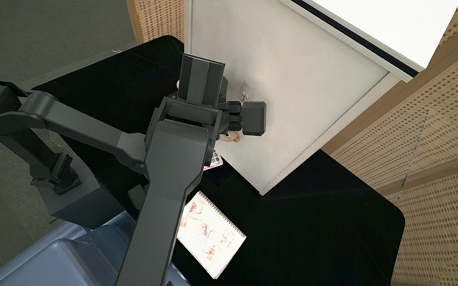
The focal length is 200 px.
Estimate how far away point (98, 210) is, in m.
0.751
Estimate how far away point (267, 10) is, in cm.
30.1
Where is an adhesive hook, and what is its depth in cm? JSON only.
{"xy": [248, 95], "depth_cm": 43.4}
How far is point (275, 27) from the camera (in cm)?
30.8
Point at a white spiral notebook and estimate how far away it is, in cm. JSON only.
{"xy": [202, 241], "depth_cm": 61.0}
